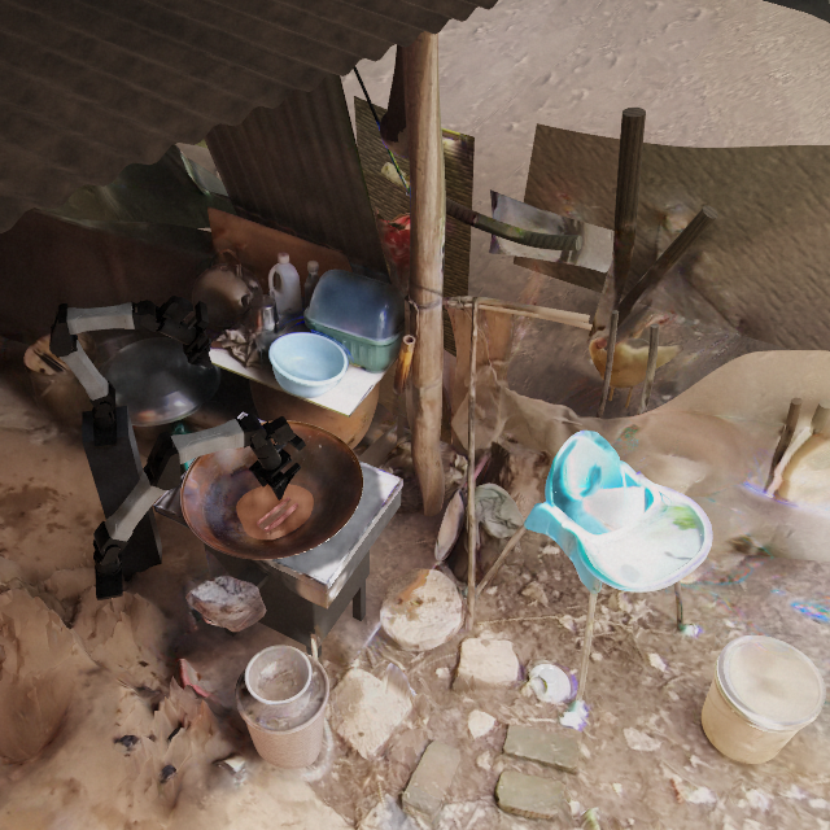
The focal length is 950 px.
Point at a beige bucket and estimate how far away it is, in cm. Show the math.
Position in the image: (751, 673)
Edges: (708, 739), (802, 653)
Span in the image = sqrt((802 - 708)^2 + (739 - 653)^2) = 127 px
Actual span: about 41.8 cm
Distance from the camera = focal length * actual span / span in the image = 950 * 41.8 / 127 = 312.7 cm
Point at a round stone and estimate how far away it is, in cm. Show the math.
Position in the image: (438, 602)
Edges: (392, 639), (451, 581)
Span in the image = sqrt((451 - 392)^2 + (639 - 581)^2) = 83 px
Actual span: about 30.7 cm
Distance from the camera = focal length * actual span / span in the image = 950 * 30.7 / 83 = 351.4 cm
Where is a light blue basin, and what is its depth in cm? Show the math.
Position in the image: (305, 366)
Edges: (275, 374), (343, 351)
Span in the image = sqrt((343 - 275)^2 + (374 - 351)^2) = 72 px
Actual span: about 24.3 cm
Distance from the camera = focal length * actual span / span in the image = 950 * 24.3 / 72 = 320.6 cm
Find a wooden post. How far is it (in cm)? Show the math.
Position in the image: (432, 231)
Edges: (409, 274), (443, 273)
Span in the image = sqrt((443 - 409)^2 + (274 - 273)^2) = 34 px
Actual span: about 10.2 cm
Distance from the camera = focal length * actual span / span in the image = 950 * 10.2 / 34 = 285.0 cm
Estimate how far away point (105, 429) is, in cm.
299.0
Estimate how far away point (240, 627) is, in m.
2.686
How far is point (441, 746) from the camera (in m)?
3.053
